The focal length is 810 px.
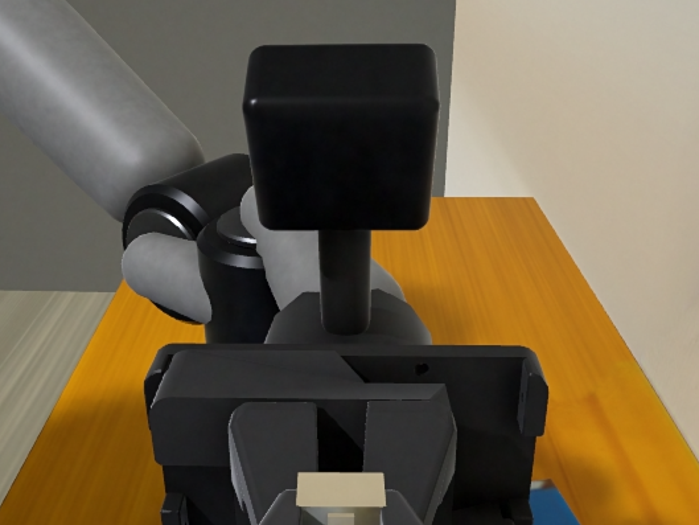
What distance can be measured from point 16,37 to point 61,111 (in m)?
0.041

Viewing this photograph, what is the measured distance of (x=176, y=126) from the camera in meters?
0.359

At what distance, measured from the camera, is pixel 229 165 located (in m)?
0.352

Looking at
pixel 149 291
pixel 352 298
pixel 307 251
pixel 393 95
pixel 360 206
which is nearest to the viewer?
pixel 393 95

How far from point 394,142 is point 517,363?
0.070 metres

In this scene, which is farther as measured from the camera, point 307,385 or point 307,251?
point 307,251

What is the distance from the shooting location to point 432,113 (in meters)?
0.168

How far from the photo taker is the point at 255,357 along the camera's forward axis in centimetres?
20.6

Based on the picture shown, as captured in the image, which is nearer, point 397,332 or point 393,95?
point 393,95

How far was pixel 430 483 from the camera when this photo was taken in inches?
6.69

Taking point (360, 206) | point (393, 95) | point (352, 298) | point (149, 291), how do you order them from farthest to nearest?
point (149, 291) → point (352, 298) → point (360, 206) → point (393, 95)

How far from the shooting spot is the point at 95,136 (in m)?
0.347

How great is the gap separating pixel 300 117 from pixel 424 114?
26 millimetres

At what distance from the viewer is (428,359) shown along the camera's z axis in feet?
0.679

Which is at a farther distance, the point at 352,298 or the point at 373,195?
the point at 352,298

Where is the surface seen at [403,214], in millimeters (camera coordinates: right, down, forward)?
(13, -11, 192)

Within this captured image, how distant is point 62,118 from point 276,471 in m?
0.236

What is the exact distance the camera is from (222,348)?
0.210 metres

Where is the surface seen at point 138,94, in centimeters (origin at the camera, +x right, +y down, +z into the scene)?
(-9.5, -7.5, 35.9)

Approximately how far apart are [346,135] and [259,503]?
79mm

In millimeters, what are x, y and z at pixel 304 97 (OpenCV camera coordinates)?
(-9, -34, 168)

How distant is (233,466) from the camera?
0.610 ft
